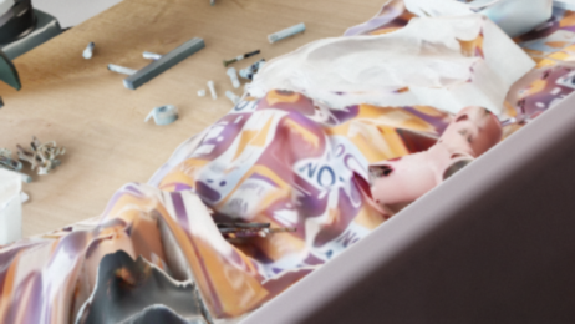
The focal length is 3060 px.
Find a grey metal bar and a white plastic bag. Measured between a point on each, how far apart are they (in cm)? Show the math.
Grey metal bar: at (158, 64), depth ≈ 370.9 cm
White plastic bag: at (354, 71), depth ≈ 347.0 cm
Difference across the image ≈ 24.7 cm
Depth difference = 370.9 - 347.0 = 23.9 cm
Straight-line distance = √(difference across the image² + depth difference²) = √(24.7² + 23.9²) = 34.4 cm
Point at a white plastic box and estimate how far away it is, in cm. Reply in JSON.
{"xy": [528, 5], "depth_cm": 354.4}
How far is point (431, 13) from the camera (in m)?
3.61
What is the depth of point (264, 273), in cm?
316.0
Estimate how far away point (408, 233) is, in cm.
261.2
